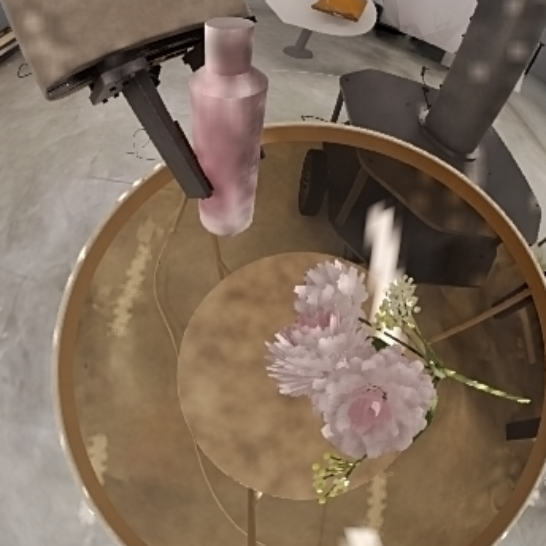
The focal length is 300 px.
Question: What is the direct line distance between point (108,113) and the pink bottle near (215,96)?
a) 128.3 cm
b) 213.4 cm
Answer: a

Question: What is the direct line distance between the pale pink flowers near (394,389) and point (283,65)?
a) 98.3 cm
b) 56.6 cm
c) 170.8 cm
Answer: c

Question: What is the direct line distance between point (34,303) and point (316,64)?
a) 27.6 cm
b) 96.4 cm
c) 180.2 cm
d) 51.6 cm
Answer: c

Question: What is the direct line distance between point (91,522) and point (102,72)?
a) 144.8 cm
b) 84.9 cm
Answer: b

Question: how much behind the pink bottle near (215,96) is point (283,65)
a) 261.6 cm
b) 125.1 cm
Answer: b

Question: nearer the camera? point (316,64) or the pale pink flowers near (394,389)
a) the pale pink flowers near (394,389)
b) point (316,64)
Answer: a

